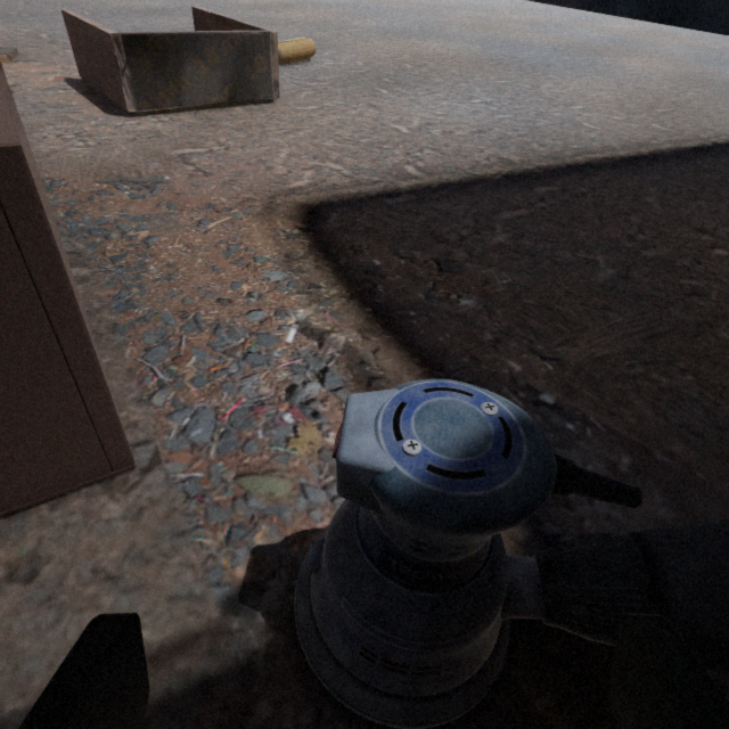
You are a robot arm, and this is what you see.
farthest of the open wooden box at x=129, y=74 and pixel x=408, y=482	The open wooden box at x=129, y=74.
distance from camera to pixel x=113, y=471	13 inches.
depth order pixel x=336, y=606 vs pixel x=111, y=453 - farther	Pixel x=111, y=453.
pixel x=439, y=443 depth (from camera)	7 inches.
closer one (pixel x=382, y=538, pixel x=580, y=625)	Pixel x=382, y=538.
